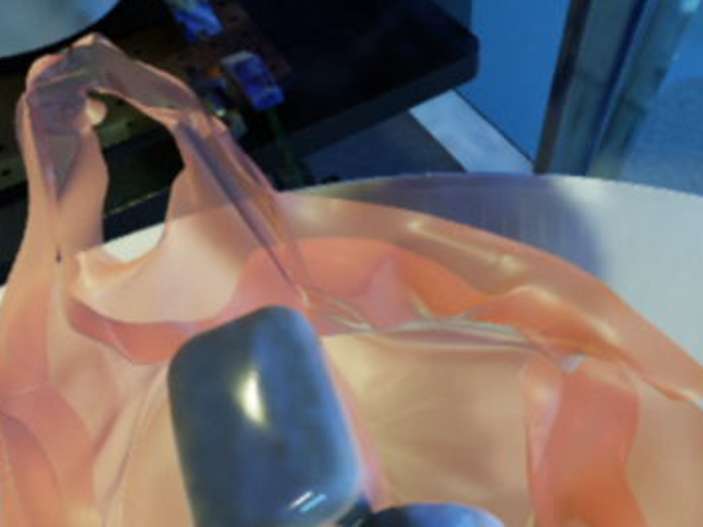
How far apart are the point at 284,151 and the rounded block @ 278,453 in real space, point to point? [metres] Roughly is fine. 0.24
Not the pixel distance, the real one: how far is the point at 29,61 from the point at 412,47? [metres] Roughly is fine. 0.28
Guess how far the rounded block @ 278,453 is from the lens. [metres] Roughly is fine. 0.12
dist the point at 517,179 to the point at 625,13? [metres] Roughly is fine. 0.94
